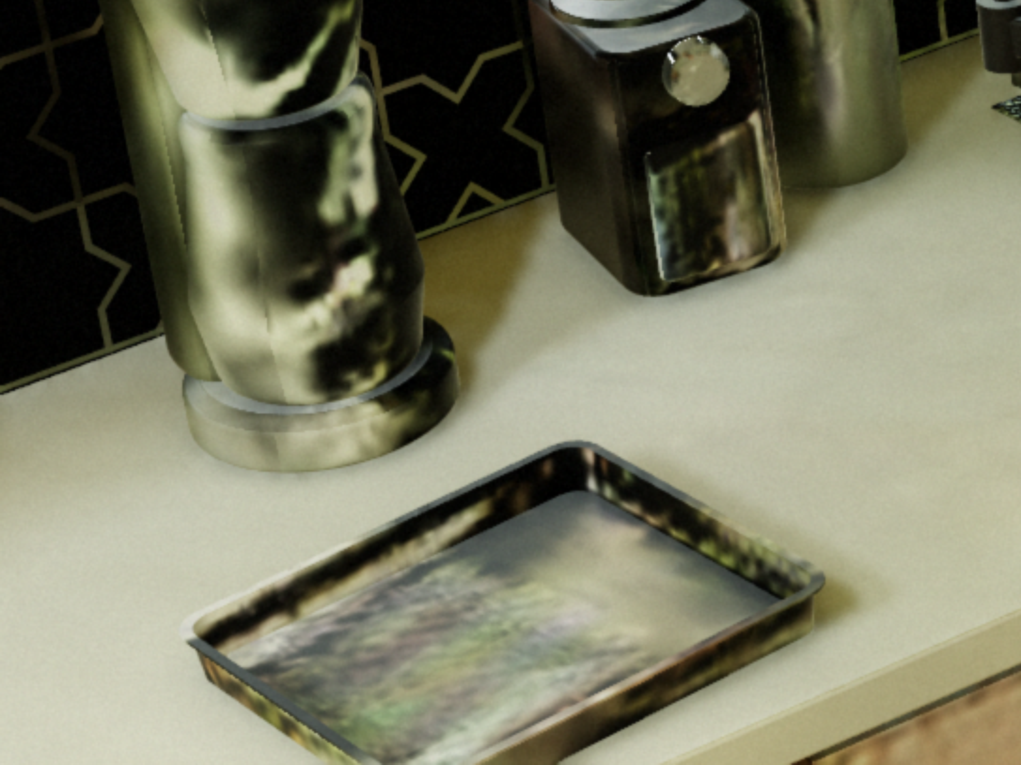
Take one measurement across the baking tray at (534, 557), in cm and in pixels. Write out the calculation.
Actual size ≈ 28.7 cm
Edge pixels: (282, 731), (733, 520)
Size in pixels = √((733 − 282)² + (731 − 520)²) = 498 px
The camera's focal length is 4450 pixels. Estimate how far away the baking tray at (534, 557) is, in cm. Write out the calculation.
Depth = focal length × actual size ÷ size in pixels = 4450 × 28.7 ÷ 498 = 256.5 cm
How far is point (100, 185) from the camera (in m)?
2.785
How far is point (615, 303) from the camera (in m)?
2.803
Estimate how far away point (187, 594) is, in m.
2.548
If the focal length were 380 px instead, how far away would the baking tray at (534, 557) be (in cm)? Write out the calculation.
Depth = focal length × actual size ÷ size in pixels = 380 × 28.7 ÷ 498 = 21.9 cm
